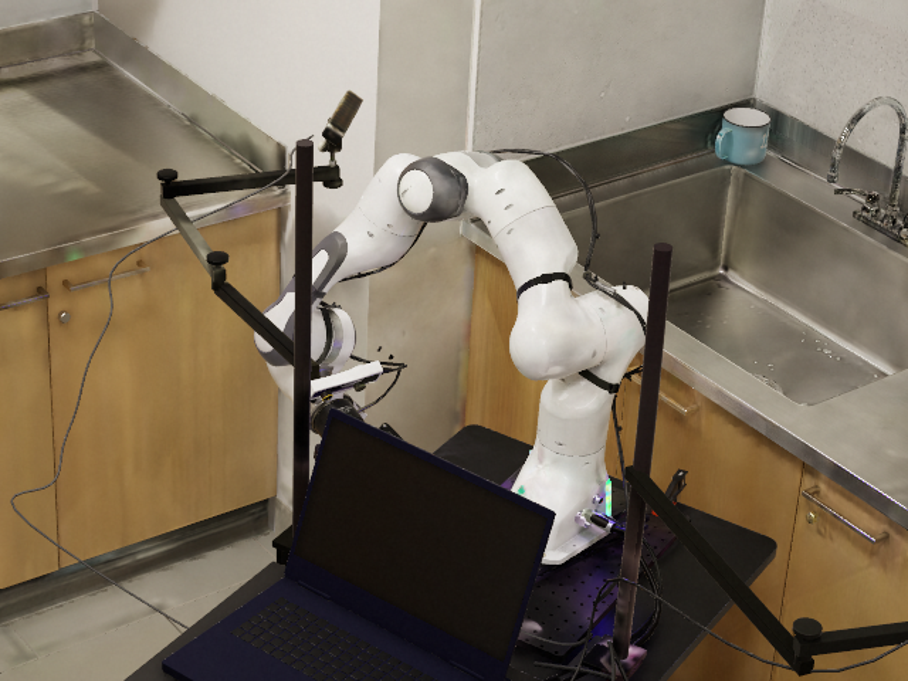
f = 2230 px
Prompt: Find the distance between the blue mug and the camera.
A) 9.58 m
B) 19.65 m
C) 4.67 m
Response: C

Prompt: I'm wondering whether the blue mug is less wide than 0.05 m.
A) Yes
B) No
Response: B

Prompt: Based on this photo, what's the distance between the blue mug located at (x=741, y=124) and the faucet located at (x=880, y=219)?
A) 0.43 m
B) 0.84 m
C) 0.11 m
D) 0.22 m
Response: A

